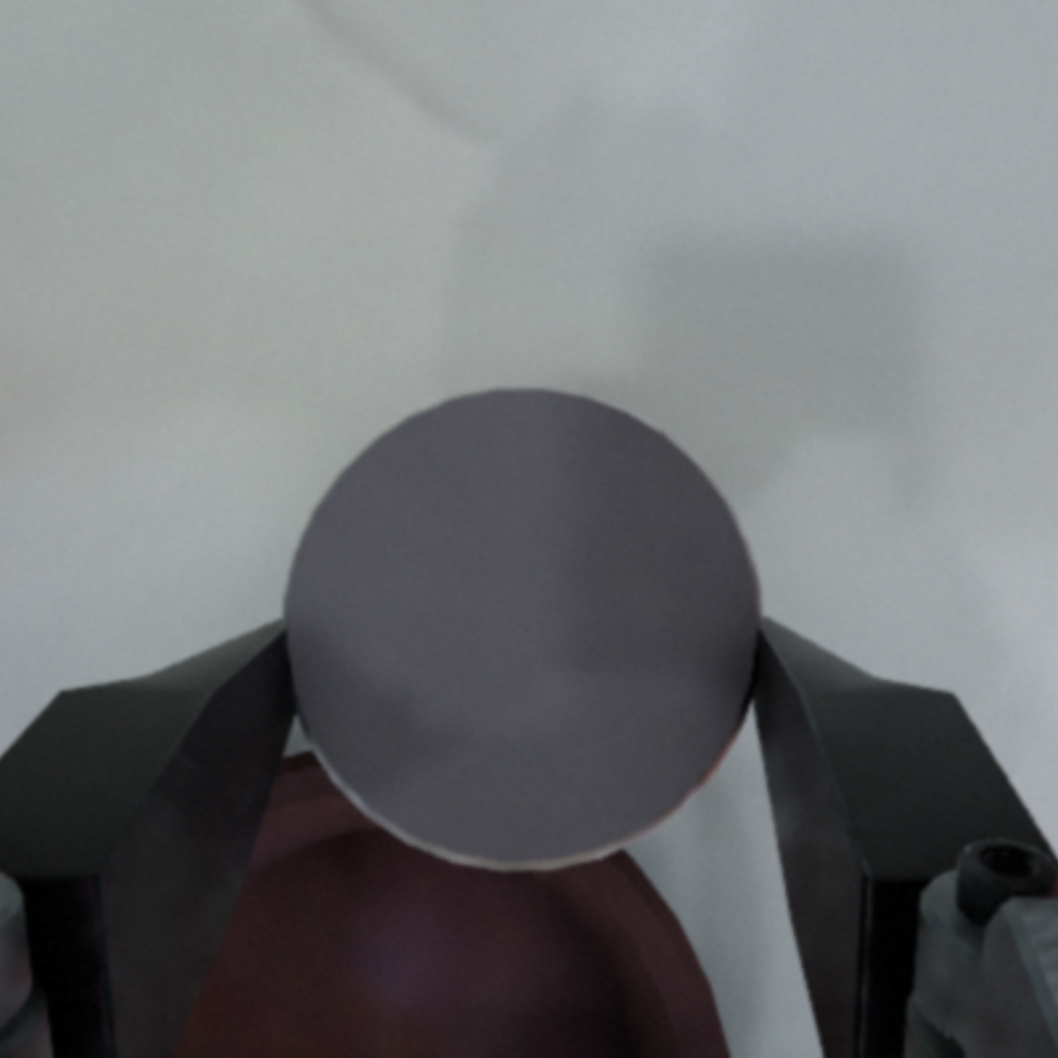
* **the grey lid grasp width (cm):** 4.6
* **viewer distance to the grey lid (cm):** 12.4
